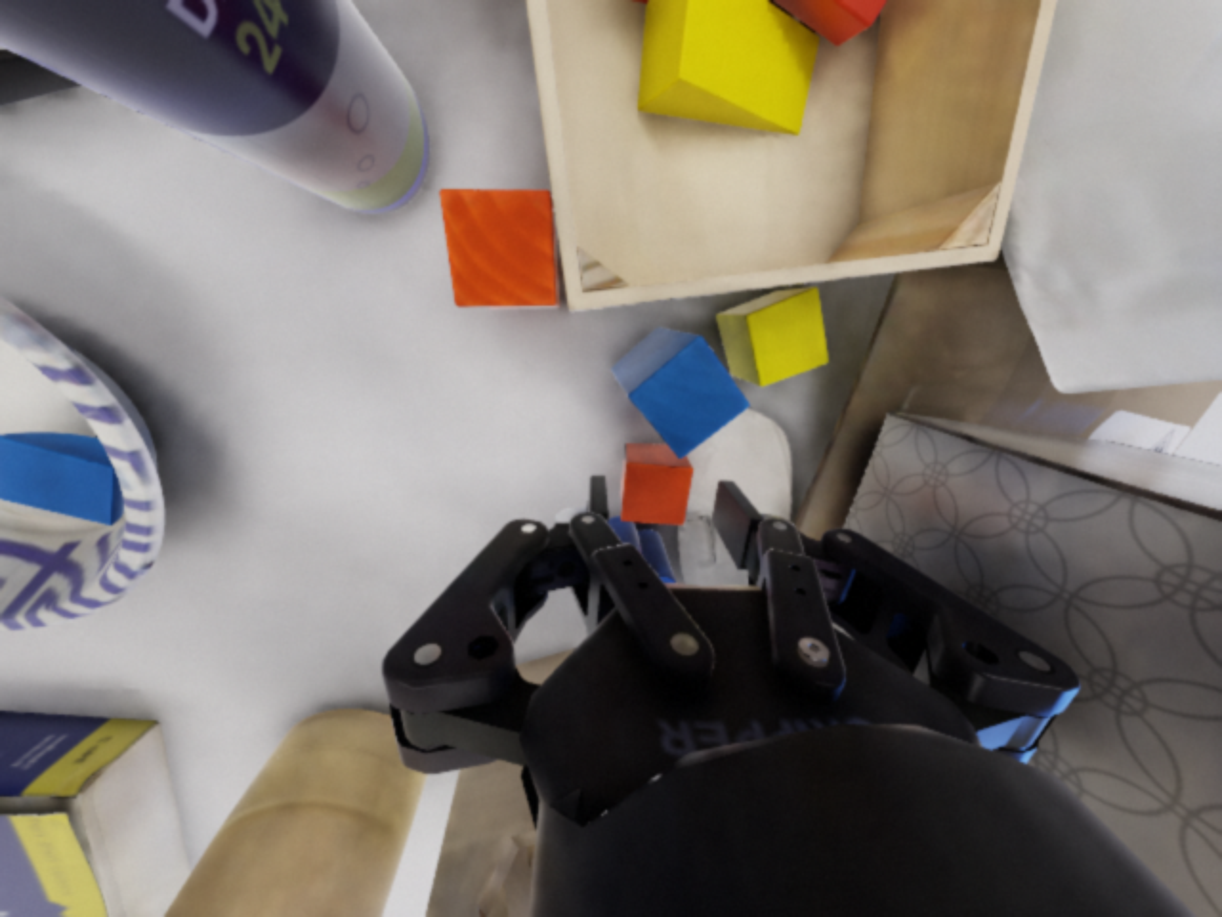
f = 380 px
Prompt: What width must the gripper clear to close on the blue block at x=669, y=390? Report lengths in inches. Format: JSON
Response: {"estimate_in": 1.2}

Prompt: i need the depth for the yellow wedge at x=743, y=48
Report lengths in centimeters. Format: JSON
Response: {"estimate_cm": 12.6}

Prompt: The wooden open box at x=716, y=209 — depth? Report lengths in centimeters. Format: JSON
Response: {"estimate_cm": 15.5}

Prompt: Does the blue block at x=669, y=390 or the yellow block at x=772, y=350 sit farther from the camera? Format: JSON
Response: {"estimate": "yellow block"}

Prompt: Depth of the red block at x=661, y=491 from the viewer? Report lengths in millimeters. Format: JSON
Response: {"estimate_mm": 168}

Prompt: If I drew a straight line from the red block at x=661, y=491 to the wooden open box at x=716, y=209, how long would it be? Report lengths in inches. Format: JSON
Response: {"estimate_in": 4.7}

